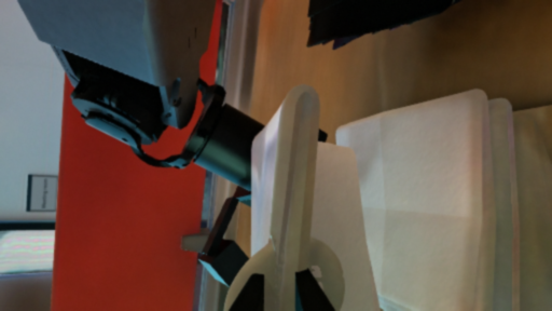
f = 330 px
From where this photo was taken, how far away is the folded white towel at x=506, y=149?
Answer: 7.6 inches
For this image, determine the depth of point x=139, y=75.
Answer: 7.7 inches
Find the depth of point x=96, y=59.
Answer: 7.9 inches
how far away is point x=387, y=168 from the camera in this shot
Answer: 10.2 inches
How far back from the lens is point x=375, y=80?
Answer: 14.3 inches
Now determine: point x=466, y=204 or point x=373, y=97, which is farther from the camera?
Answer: point x=373, y=97
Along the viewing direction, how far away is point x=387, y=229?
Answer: 10.1 inches
